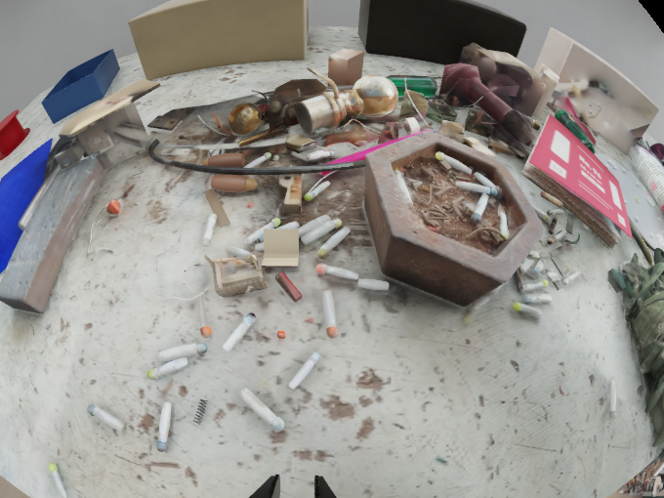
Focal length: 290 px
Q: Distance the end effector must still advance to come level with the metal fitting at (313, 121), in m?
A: Roughly 0.126 meters.
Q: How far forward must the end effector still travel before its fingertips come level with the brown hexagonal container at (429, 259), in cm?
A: I'd say 5.9 centimeters.
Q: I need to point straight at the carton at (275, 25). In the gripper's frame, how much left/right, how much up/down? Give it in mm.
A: You'd move 46 millimeters left and 404 millimeters up.
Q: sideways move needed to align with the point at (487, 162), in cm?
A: I'd say 12.3 centimeters right.
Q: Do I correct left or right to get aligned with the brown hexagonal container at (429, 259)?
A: Going by the photo, right.
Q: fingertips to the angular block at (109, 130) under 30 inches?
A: Yes
